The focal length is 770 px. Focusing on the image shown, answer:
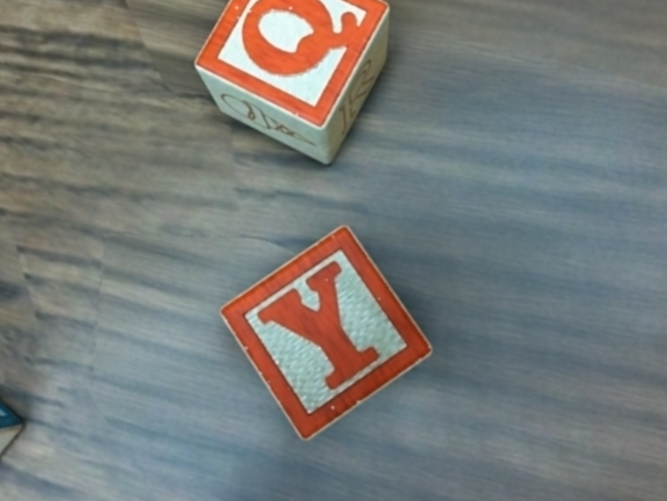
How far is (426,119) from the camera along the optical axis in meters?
0.183

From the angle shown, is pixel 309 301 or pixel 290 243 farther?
pixel 290 243

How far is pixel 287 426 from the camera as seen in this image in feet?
0.572

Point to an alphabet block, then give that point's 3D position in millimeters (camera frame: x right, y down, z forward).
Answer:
[300,72], at (-7, -35, 153)

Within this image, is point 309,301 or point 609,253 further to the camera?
point 609,253

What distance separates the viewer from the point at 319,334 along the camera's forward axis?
146 millimetres

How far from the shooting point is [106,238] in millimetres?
182

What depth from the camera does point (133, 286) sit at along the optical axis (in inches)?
7.10

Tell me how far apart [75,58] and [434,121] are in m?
0.089

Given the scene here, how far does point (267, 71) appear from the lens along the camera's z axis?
15.3 cm

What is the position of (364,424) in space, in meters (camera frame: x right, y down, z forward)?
(0.007, 0.039, 0.174)

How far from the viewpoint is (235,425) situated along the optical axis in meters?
0.175

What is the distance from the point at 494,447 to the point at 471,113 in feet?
0.251

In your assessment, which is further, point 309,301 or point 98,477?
point 98,477

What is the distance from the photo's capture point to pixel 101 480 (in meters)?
0.175

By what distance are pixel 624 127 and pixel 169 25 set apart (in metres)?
0.112

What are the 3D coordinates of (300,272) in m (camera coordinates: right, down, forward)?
(-0.006, 0.004, 0.148)

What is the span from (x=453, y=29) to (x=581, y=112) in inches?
1.43
